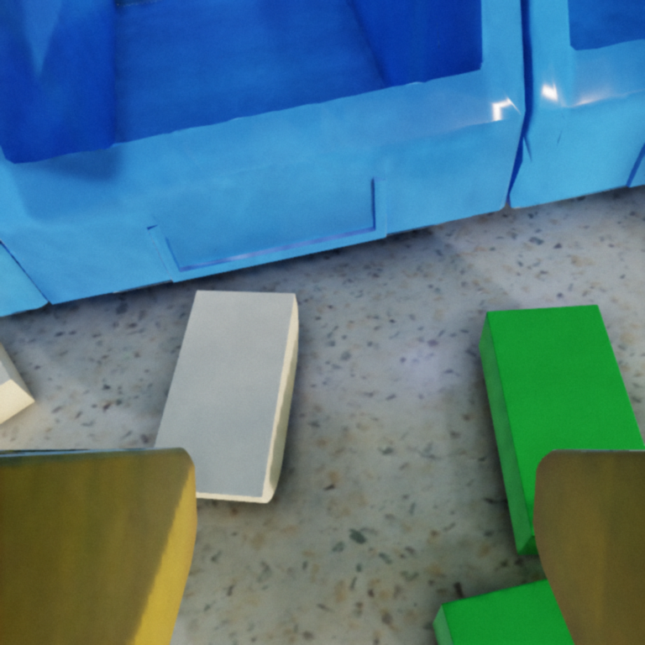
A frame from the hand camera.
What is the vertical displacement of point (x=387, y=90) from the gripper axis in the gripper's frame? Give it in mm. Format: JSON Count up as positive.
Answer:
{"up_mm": 76}
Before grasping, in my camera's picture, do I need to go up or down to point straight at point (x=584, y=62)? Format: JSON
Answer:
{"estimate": "up"}
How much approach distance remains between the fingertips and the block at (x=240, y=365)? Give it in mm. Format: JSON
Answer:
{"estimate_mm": 87}
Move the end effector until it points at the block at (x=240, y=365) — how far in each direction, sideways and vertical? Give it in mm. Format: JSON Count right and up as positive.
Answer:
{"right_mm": -29, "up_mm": 0}
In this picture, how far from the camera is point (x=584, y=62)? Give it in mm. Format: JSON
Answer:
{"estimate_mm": 163}
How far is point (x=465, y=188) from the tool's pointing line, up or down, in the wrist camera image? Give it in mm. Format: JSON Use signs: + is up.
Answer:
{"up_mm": 52}
